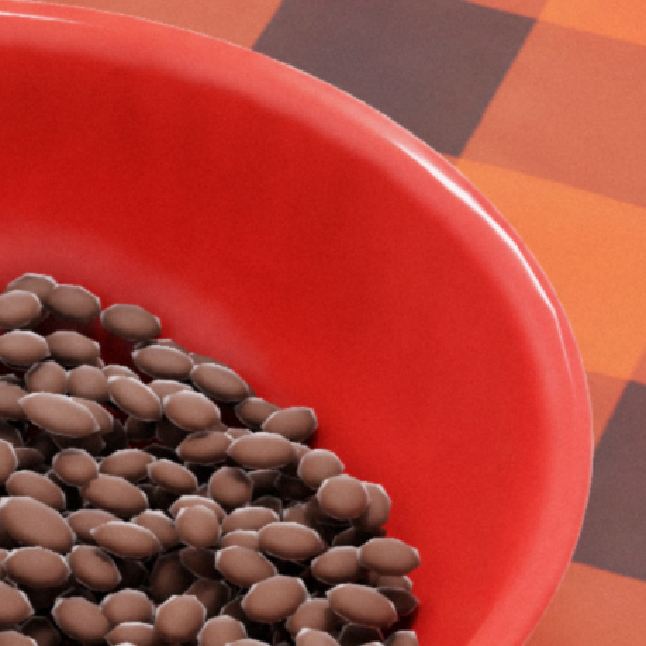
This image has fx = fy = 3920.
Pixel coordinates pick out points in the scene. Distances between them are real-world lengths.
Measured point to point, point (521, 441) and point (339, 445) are 4.6 cm apart.
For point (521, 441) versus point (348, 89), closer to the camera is point (521, 441).
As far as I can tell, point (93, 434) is 54.0 cm from the camera.
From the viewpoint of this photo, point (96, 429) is 53.6 cm away.
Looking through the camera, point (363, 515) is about 51.9 cm away.
